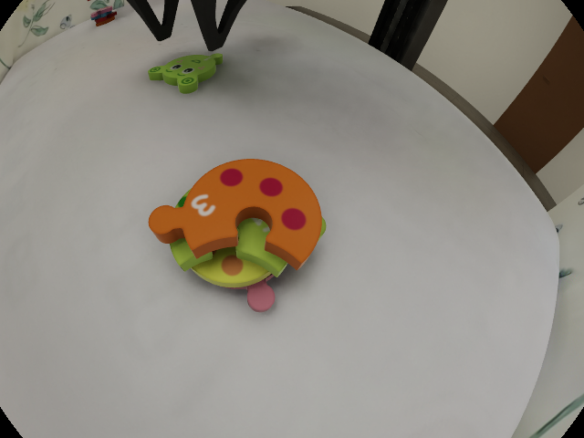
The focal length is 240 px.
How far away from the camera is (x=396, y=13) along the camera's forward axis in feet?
1.139

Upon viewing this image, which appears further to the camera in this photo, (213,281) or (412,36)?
(412,36)

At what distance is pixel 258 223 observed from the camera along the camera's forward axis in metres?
0.089

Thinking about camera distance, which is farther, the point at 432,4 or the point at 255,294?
the point at 432,4

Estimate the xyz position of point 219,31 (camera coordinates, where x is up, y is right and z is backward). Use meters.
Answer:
(0.141, -0.054, -0.135)

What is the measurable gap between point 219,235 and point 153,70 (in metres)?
0.189

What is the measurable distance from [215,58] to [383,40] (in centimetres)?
45.6

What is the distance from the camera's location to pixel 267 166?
0.092 meters

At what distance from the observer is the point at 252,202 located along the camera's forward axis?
0.083 metres

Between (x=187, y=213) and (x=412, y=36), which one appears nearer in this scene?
(x=187, y=213)

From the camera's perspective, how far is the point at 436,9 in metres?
0.315

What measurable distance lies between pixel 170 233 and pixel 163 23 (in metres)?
0.207

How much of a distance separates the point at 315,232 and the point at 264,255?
0.020 m

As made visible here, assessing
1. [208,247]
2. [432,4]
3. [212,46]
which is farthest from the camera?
[432,4]

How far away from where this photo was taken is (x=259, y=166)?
0.300ft

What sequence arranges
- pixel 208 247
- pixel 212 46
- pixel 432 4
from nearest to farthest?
pixel 208 247, pixel 212 46, pixel 432 4

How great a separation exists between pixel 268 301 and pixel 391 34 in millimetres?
589

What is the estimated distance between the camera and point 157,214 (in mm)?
74

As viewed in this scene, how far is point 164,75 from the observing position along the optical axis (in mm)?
156

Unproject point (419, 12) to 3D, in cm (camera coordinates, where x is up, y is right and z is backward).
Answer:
(43.1, 26.6, -31.5)

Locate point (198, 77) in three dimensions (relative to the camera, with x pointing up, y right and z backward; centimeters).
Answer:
(11.6, -7.7, -16.2)

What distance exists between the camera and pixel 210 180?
0.277 feet
